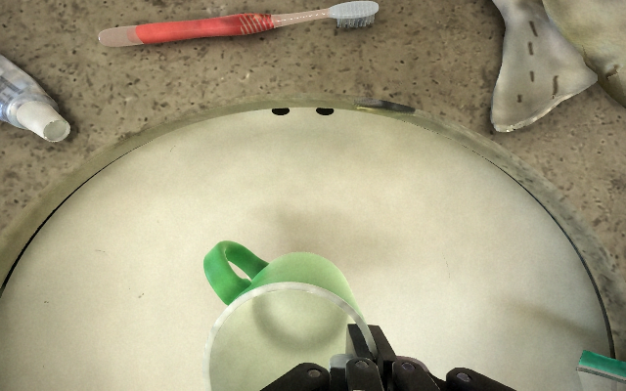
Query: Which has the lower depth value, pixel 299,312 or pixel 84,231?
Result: Pixel 299,312.
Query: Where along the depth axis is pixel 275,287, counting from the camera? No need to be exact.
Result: Approximately 5 in.
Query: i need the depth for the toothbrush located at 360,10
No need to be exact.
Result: Approximately 8 in.
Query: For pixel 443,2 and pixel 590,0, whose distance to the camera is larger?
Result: Pixel 443,2.
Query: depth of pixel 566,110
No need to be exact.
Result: Approximately 8 in.
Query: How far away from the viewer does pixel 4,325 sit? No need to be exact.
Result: Approximately 9 in.
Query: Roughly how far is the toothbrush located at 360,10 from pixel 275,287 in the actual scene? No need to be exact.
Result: Approximately 7 in.
